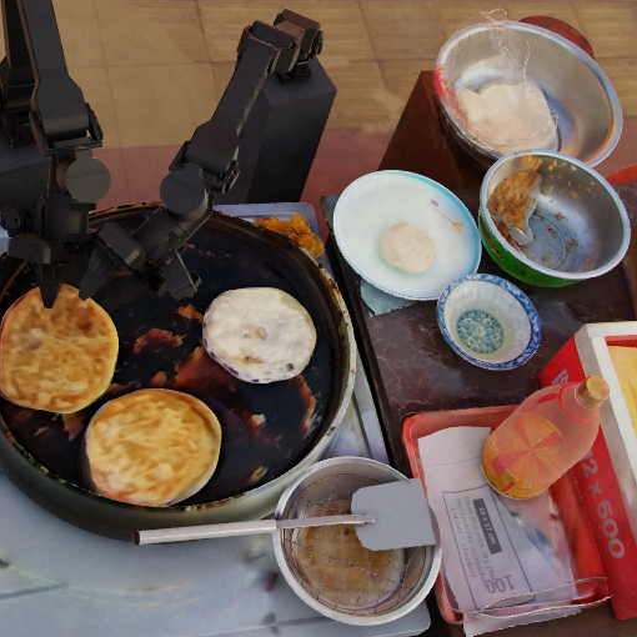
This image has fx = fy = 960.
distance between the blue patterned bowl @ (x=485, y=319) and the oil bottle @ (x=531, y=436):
0.33 m
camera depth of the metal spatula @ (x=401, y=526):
1.33 m
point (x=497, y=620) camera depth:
1.31 m
